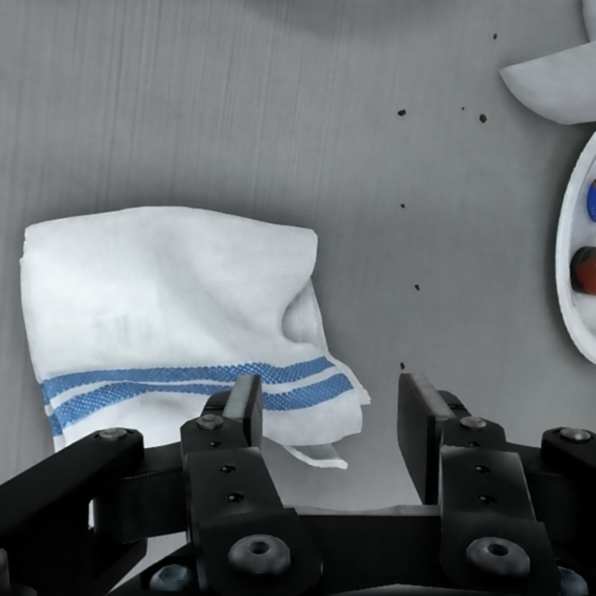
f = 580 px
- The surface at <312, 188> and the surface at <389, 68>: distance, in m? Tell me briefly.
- roughly 0.093 m
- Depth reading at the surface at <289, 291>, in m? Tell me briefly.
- The surface at <289, 291> sits about 0.303 m away.
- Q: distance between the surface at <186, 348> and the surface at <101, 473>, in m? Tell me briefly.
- I'd say 0.145 m.
